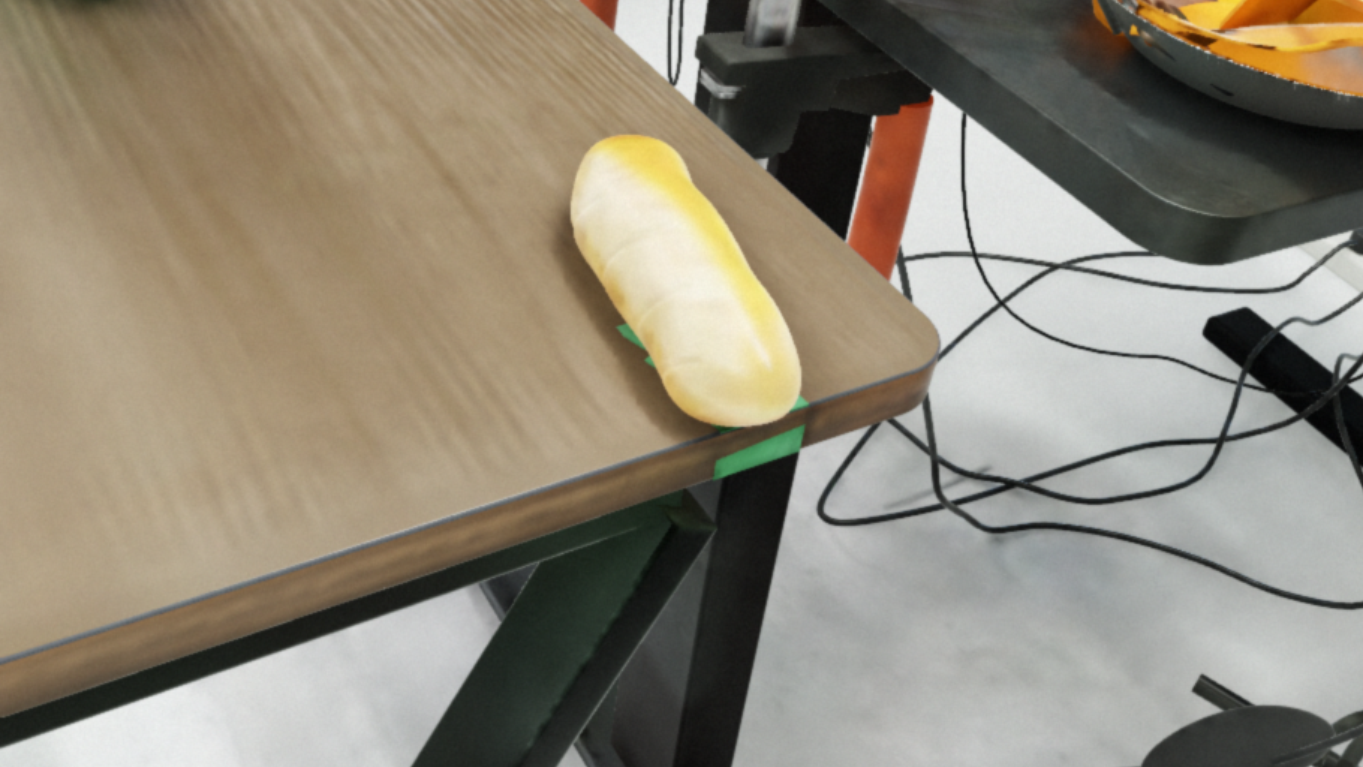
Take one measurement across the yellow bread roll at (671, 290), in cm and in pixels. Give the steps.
True size ≈ 3.1 cm
Edge pixels: (624, 320), (739, 248)
Apparent size = √((739 - 624)² + (320 - 248)²) = 136 px
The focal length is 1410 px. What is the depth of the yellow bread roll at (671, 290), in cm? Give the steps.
Depth = focal length × true size / apparent size = 1410 × 3.1 / 136 = 32.1 cm
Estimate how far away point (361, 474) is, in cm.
27.6
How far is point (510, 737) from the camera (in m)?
0.34
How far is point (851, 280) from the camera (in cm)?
35.8
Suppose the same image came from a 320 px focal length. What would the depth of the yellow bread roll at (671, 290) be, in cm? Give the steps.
Depth = focal length × true size / apparent size = 320 × 3.1 / 136 = 7.3 cm
